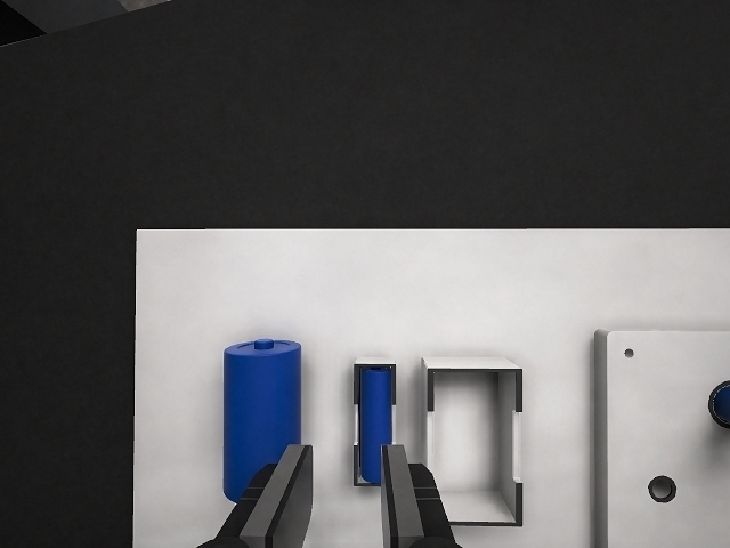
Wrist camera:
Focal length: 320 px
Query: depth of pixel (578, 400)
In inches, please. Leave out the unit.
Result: 6.1
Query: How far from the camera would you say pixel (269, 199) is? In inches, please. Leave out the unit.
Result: 6.6
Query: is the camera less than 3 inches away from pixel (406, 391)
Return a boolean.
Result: False
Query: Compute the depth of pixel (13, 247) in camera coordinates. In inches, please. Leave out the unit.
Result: 6.9
